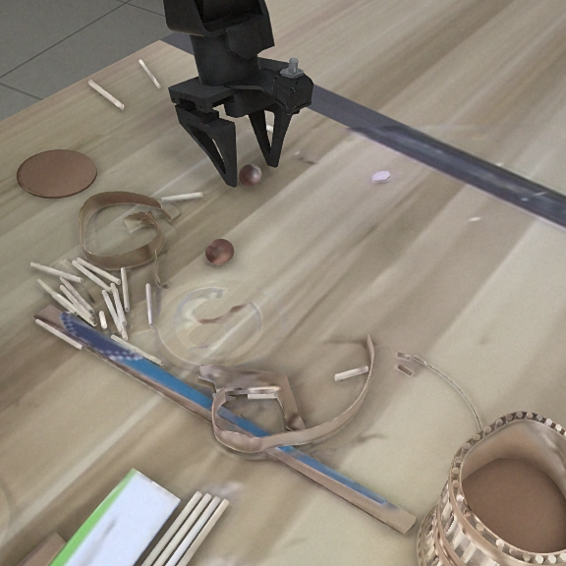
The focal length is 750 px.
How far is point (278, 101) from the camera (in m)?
0.64
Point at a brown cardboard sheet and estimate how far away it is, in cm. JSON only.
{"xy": [36, 558], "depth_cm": 46.3}
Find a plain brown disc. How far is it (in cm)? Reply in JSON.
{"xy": [57, 174], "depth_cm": 73.9}
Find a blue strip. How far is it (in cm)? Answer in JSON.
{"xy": [49, 316], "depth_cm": 61.5}
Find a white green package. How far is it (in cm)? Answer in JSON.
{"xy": [126, 513], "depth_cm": 48.8}
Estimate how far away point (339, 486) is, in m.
0.53
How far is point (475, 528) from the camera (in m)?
0.43
